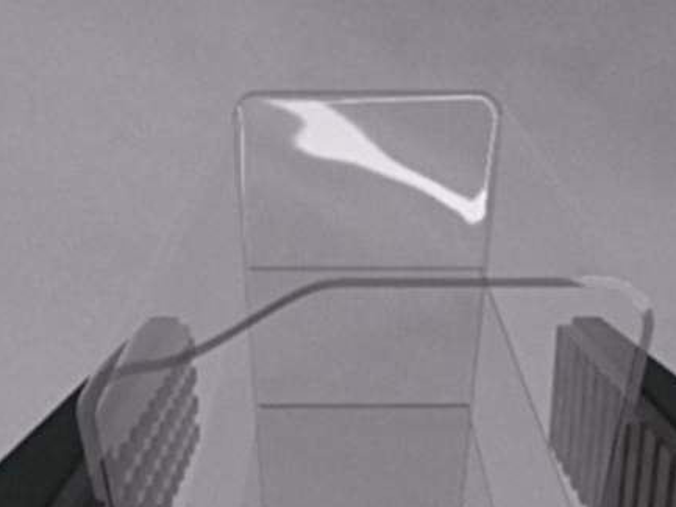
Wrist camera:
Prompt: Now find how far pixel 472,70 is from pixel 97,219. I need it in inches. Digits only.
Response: 4.5

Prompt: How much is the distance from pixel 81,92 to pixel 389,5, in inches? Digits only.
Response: 3.3

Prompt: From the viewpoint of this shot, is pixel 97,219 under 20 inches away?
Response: yes

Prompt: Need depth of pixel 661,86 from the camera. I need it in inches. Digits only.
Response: 7.8

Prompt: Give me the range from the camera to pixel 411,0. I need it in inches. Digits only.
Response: 7.5

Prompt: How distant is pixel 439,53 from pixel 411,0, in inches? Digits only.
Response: 0.6

